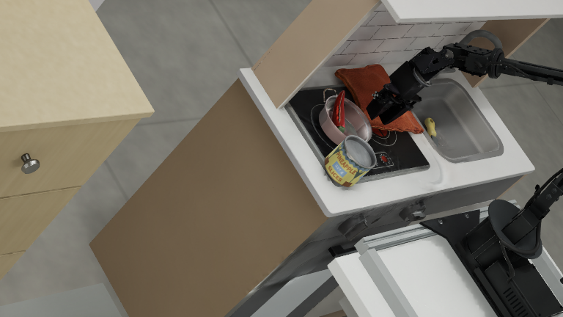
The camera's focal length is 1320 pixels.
### How much distance lies between the tap spout @ x=468, y=39 and the red chili pepper @ x=339, y=113, point to point, in meters?
0.44 meters

### Say the depth of the tap spout @ x=468, y=39. Use meters.
2.50 meters

### How much distance separates the camera from point x=421, y=26, in meters?
2.40 meters

### Depth of point x=550, y=139 minus depth of point x=372, y=140, in meters?
1.65 meters

### Are the camera and the red chili pepper @ x=339, y=113 separated by more than 2.8 meters?
nope

### please estimate depth for the can @ x=333, y=165
Use meters.
2.09 meters

### Length of the straight line joining the can @ x=333, y=165 and point x=165, y=92, in meters?
0.87 meters

